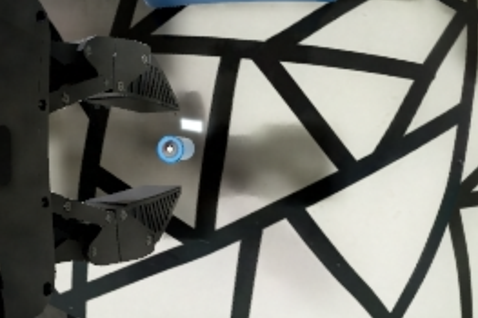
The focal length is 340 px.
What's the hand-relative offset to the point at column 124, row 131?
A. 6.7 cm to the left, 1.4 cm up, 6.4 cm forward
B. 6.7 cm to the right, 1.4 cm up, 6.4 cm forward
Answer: A
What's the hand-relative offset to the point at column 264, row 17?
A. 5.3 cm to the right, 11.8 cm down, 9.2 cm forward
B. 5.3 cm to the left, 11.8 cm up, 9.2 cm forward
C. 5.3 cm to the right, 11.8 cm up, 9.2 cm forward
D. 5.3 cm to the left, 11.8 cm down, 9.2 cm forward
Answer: C
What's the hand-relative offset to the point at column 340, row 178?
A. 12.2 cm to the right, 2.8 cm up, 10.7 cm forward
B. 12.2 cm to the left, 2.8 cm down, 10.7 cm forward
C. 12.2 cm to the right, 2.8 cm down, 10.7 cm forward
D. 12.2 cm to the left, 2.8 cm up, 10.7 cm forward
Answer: C
